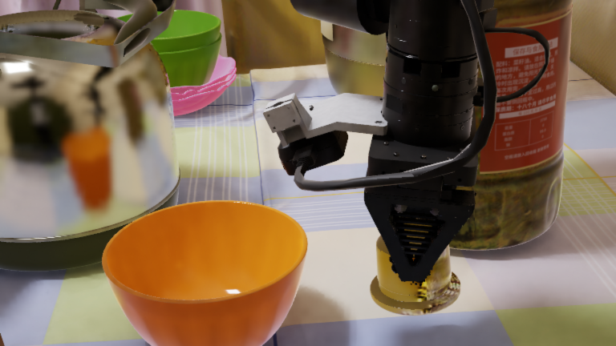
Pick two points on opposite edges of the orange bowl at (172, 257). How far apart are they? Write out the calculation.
Actual size ≈ 14.4 cm
Edge pixels: (105, 273), (302, 273)
Size in the image = 302 − 105 = 197 px
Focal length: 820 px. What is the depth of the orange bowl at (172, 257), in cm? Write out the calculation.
Distance = focal length × actual size ÷ size in the image = 820 × 14.4 ÷ 197 = 59.9 cm
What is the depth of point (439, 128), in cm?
49.5
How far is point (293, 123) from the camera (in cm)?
50.8
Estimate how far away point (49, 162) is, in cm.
67.0
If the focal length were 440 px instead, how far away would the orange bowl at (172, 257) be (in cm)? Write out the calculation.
Distance = focal length × actual size ÷ size in the image = 440 × 14.4 ÷ 197 = 32.2 cm
